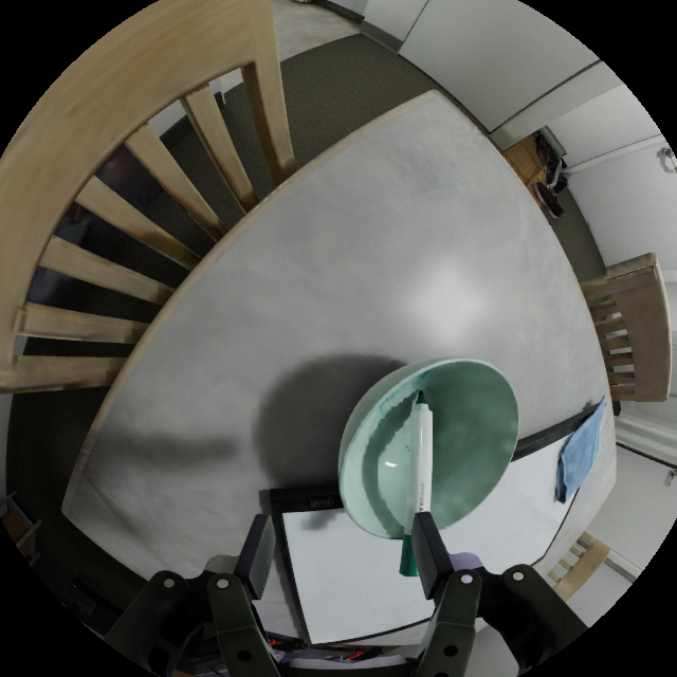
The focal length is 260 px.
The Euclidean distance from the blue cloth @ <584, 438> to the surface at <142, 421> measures 586 mm.
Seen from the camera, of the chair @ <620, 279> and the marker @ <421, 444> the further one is the chair.
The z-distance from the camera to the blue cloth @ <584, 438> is 272 mm.
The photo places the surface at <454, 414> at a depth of 223 mm.
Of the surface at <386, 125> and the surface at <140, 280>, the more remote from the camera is the surface at <140, 280>.
